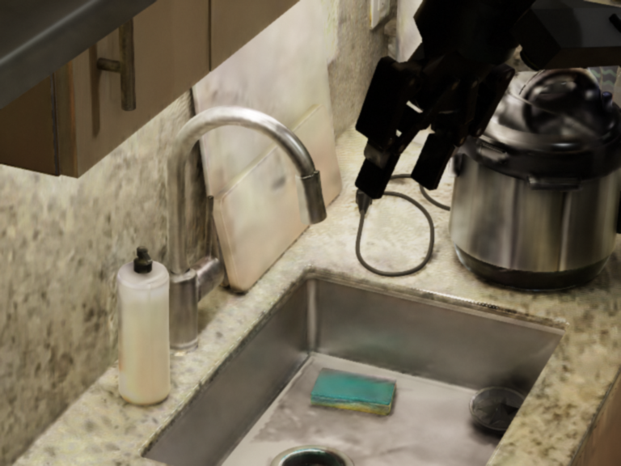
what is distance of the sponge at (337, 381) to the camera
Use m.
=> The sponge at (337, 381) is at a depth of 2.56 metres.
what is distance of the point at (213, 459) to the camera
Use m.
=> The point at (213, 459) is at a depth of 2.41 metres.
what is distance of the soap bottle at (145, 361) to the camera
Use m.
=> The soap bottle at (145, 361) is at a depth of 2.25 metres.
